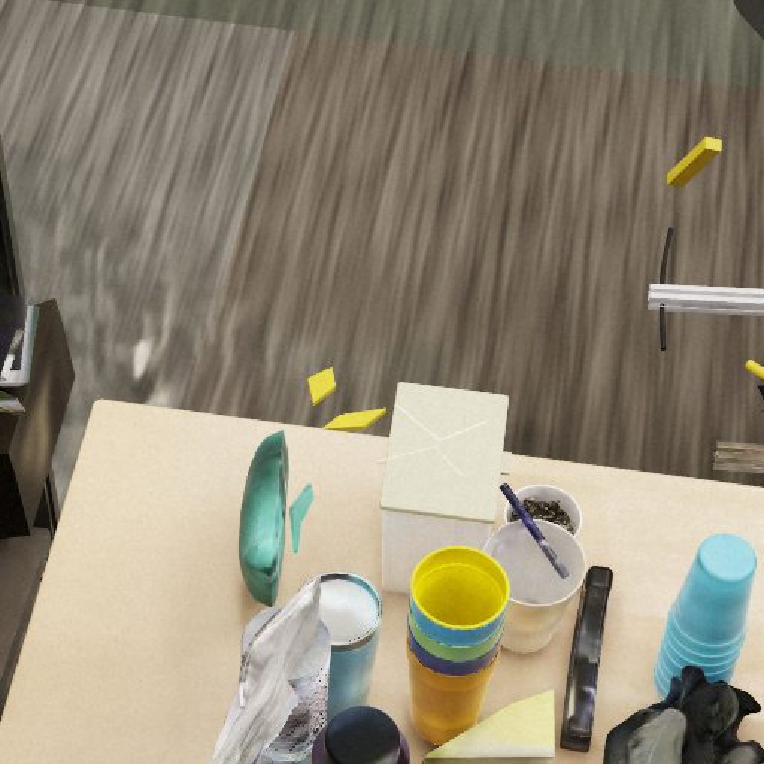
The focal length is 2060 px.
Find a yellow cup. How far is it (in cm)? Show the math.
Location: (445, 578)
Edge pixels: (410, 587), (509, 587)
Size in the image = 509 - 410 = 99 px
Actual size: about 8.9 cm
Distance = focal length * actual size / size in the image = 2060 * 8.9 / 99 = 185.2 cm
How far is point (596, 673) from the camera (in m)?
2.013
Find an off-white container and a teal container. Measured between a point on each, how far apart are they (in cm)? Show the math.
Off-white container: at (449, 508), depth: about 197.8 cm
Teal container: at (266, 494), depth: about 197.6 cm
Difference across the image: about 17.7 cm
Depth difference = 197.8 - 197.6 = 0.2 cm
Total distance = sqrt(difference across the image^2 + depth difference^2) = sqrt(17.7^2 + 0.2^2) = 17.7 cm
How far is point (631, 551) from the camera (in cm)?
214.3
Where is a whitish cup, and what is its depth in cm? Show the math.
Location: (531, 573)
Edge pixels: (509, 648), (545, 521)
Size in the image = sqrt((545 - 509)^2 + (648 - 521)^2) = 132 px
Actual size: about 13.6 cm
Distance = focal length * actual size / size in the image = 2060 * 13.6 / 132 = 212.2 cm
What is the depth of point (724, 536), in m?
1.892
